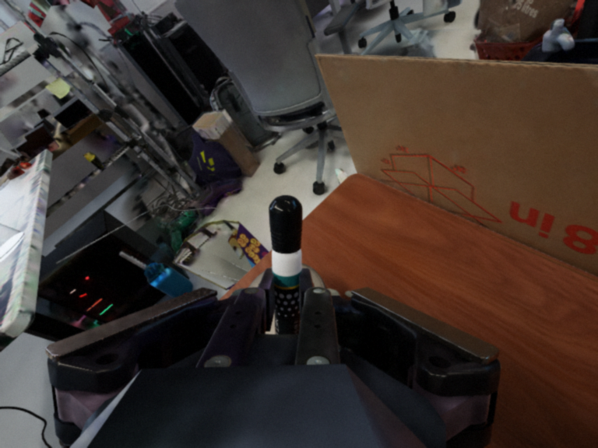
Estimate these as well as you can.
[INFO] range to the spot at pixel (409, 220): 0.35 m.
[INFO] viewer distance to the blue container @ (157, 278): 1.45 m.
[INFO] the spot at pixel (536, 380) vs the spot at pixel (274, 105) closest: The spot at pixel (536, 380).
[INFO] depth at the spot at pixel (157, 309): 0.11 m.
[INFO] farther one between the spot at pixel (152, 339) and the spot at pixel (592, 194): The spot at pixel (592, 194).
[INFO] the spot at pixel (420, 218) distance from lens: 0.34 m.
